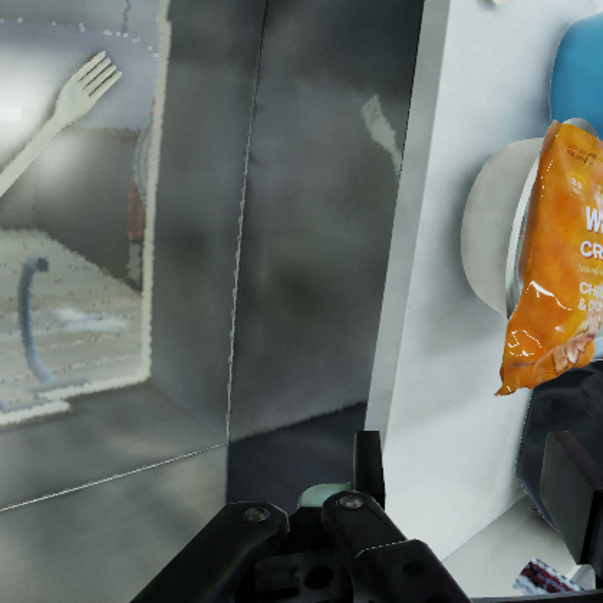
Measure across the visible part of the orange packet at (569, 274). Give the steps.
Real size: about 15.3 cm
Edge pixels: (551, 379), (595, 137)
Size in pixels = sqrt((595 - 551)^2 + (379 - 137)^2) = 246 px
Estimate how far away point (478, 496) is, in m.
0.54
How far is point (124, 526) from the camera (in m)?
0.38
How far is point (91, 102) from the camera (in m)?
0.34
